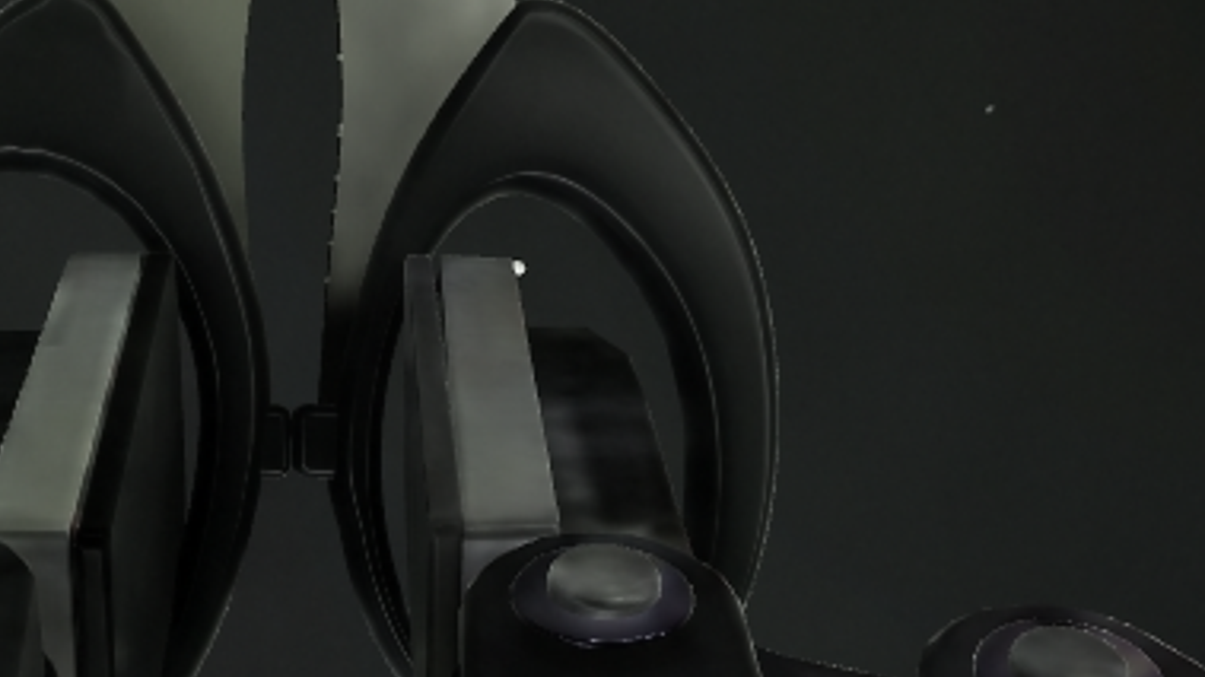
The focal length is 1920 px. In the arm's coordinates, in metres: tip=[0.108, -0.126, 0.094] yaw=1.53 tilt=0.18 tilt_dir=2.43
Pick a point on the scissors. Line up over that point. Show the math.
Scissors: at (592, 144)
Spot straight below the gripper: (222, 71)
Gap right in the picture: about 0.019 m
Gap up in the picture: about 0.016 m, after correcting for the viewing angle (in raw pixels, the point is below the landing spot)
Picture right, in the arm's axes = (cos(yaw), sin(yaw)) = (cos(1.53), sin(1.53)) = (0.041, 0.999)
Picture up, in the arm's axes = (-sin(yaw), cos(yaw)) = (-0.999, 0.041)
Move = gap right * picture right + gap up * picture up = 0.019 * (0.041, 0.999) + 0.016 * (-0.999, 0.041) = (-0.015, 0.020) m
Goal = tip + move = (0.108, -0.126) + (-0.015, 0.020) = (0.093, -0.106) m
Length of the move = sqrt((-0.015)^2 + 0.020^2) = 0.025 m
Lined up to begin with (within 0.02 m)? 0.025 >= 0.02, so no
